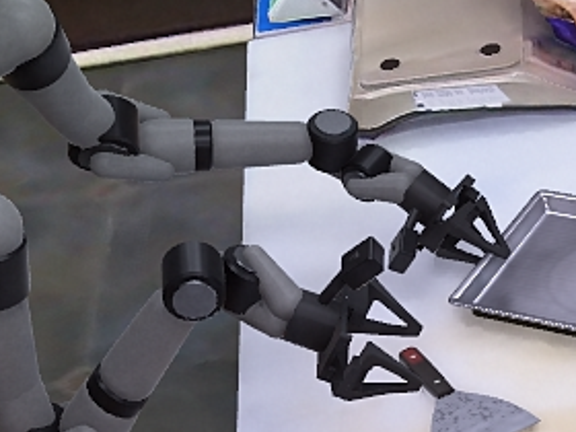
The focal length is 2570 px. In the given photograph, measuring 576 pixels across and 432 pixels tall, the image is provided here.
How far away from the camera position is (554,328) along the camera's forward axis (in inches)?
118.71

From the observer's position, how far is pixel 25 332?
2657 mm

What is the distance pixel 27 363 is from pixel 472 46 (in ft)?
3.28

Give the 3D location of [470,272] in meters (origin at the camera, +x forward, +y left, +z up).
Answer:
(3.099, -0.219, -0.068)

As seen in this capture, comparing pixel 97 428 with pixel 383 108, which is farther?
pixel 383 108

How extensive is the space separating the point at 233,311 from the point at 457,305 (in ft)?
1.64

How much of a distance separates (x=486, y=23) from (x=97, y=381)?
3.406 feet

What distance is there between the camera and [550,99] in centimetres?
338.7

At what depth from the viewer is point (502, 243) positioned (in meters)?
3.12

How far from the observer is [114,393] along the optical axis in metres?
2.65

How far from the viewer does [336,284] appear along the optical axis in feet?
8.51

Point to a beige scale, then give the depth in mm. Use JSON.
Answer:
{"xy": [406, 25], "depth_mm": 3518}

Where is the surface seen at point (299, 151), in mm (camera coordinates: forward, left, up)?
(3152, -14, 80)

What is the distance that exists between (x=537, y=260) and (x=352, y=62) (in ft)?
1.65

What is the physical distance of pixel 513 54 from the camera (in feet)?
11.15

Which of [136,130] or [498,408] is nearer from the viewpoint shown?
[498,408]

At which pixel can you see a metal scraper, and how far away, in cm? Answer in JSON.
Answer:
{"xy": [457, 410], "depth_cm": 293.5}

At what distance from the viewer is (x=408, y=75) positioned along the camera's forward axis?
3411 millimetres

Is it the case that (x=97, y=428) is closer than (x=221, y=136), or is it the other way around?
(x=97, y=428)
